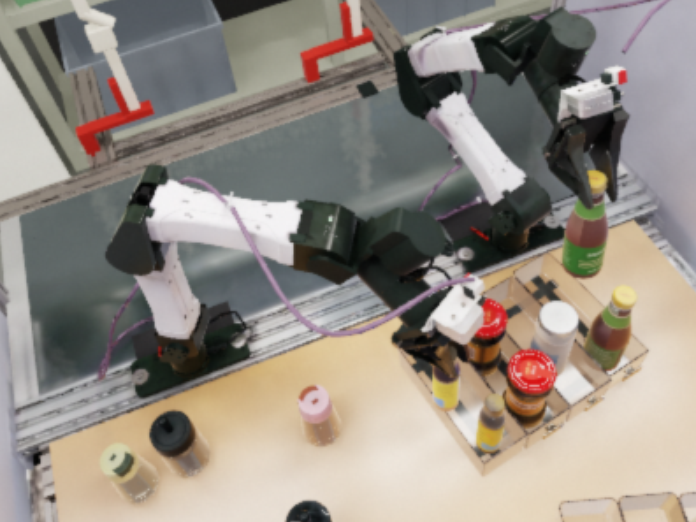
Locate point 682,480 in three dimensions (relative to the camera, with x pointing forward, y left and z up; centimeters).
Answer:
(104.9, -47.8, -31.2)

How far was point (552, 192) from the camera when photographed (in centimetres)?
136.8

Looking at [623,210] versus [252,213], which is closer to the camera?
[252,213]

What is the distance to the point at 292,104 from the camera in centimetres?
157.6

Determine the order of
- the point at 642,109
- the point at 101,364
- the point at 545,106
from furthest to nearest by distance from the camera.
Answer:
the point at 642,109 > the point at 101,364 > the point at 545,106

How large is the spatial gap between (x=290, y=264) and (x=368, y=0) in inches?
45.07

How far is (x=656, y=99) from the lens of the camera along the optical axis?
4.025 ft

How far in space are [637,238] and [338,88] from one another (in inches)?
28.14

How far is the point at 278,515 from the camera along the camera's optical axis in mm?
1069

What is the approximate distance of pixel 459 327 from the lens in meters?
0.782

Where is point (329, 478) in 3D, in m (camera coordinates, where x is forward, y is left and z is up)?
(1.093, 0.029, -0.327)

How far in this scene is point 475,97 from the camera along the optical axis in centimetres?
153.7

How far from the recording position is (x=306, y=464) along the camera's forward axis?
110.8 cm

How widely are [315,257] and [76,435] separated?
2.001 ft

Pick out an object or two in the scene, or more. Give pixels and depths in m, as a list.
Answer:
- yellow cap sauce bottle (582, 259): 1.028 m

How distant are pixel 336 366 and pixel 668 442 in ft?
1.693

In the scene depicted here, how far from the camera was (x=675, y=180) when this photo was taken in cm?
125.2

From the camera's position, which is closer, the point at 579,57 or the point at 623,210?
the point at 579,57
